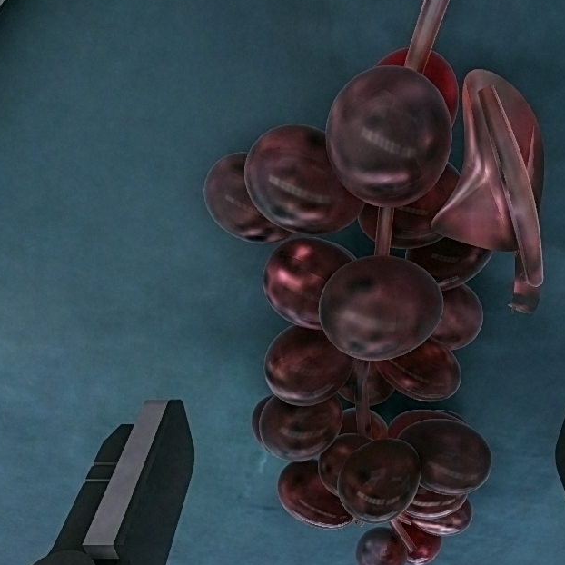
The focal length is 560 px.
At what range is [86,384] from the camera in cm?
17.1

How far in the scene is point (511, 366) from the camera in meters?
0.152

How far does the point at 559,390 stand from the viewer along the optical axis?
0.509ft

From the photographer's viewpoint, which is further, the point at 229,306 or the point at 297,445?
the point at 229,306

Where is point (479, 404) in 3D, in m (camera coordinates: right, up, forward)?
(0.060, -0.037, 0.161)

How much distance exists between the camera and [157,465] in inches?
4.24

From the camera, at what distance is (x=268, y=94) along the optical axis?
123mm

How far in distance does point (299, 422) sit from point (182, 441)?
0.085ft

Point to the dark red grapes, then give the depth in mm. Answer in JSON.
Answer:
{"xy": [291, 190], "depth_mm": 87}

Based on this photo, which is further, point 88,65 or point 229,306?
point 229,306

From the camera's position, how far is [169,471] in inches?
4.50

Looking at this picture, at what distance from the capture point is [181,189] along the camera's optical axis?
0.446ft

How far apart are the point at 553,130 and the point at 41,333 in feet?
0.461

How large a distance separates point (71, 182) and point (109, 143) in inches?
0.55

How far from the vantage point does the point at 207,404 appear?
0.171m

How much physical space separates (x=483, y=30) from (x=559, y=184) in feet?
0.126

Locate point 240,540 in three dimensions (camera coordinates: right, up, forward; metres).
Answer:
(-0.016, -0.098, 0.206)

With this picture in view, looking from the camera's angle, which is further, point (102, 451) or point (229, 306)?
point (229, 306)
